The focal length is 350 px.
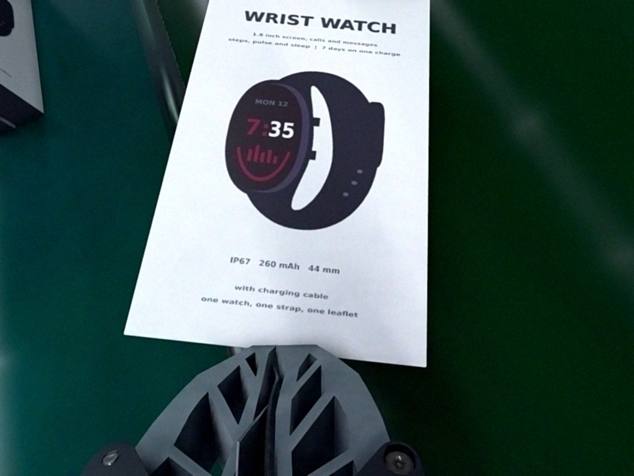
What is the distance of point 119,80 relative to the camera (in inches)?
9.88

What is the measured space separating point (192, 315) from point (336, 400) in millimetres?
58

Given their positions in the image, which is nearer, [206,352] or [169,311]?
[169,311]

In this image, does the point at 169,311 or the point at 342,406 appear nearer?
the point at 342,406

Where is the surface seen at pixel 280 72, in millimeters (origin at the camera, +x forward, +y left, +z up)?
(144, 15, 69)

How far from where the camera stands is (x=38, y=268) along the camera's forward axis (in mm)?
215

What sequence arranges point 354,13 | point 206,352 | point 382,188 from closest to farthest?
point 382,188
point 354,13
point 206,352

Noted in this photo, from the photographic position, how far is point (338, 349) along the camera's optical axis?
112 millimetres

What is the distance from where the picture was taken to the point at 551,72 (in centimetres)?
19.5

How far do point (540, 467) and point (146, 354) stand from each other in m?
0.19

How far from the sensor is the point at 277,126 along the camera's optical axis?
0.14 meters

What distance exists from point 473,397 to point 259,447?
0.388 feet

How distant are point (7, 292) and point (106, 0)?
23.6 cm

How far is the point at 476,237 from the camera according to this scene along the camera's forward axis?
0.17 metres

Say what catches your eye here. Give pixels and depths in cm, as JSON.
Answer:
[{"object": "white watch box", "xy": [343, 147], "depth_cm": 13.3}]

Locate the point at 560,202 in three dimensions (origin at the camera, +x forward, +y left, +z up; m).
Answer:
(0.173, -0.122, 0.018)

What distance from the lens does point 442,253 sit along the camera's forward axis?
0.18 m

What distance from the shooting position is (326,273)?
119mm
